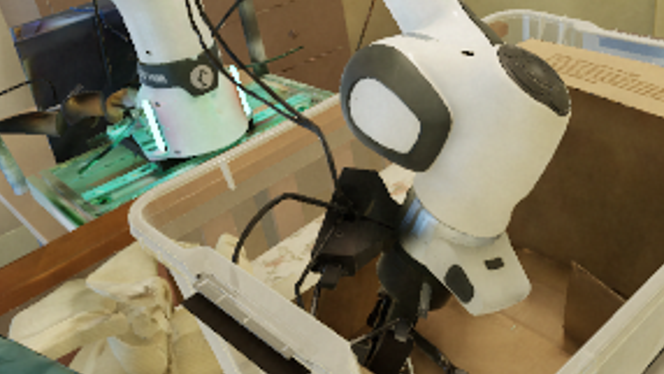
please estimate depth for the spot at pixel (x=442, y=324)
0.777 m.
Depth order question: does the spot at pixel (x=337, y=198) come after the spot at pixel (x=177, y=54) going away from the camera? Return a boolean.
False
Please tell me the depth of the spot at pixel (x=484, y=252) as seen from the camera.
0.566 m.
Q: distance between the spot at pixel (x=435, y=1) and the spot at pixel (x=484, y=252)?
0.232 m.
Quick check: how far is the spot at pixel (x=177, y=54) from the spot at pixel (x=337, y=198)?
0.504 m.
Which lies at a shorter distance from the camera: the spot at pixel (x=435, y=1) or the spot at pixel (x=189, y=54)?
The spot at pixel (x=435, y=1).
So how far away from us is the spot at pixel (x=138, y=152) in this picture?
1.112 m.
